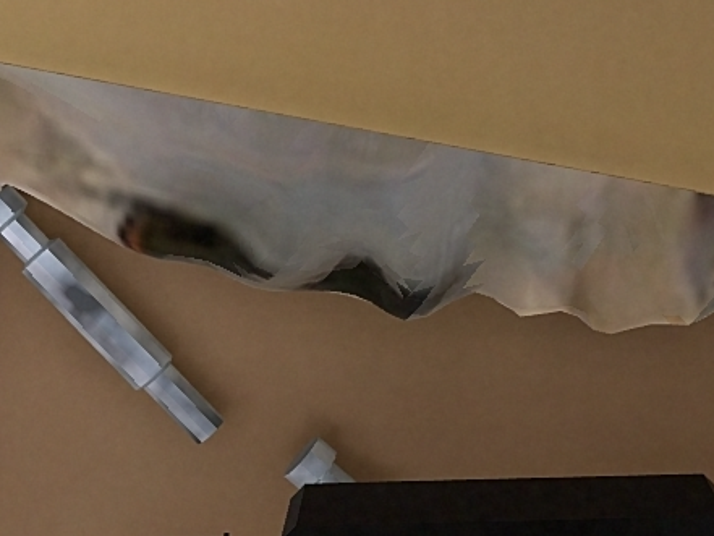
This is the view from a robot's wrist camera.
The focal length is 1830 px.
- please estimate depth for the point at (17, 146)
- 20.4 centimetres
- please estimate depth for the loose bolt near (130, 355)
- 21.9 centimetres
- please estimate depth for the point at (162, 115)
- 18.3 centimetres
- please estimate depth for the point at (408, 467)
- 22.7 centimetres
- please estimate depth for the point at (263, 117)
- 17.7 centimetres
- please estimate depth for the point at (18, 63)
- 9.2 centimetres
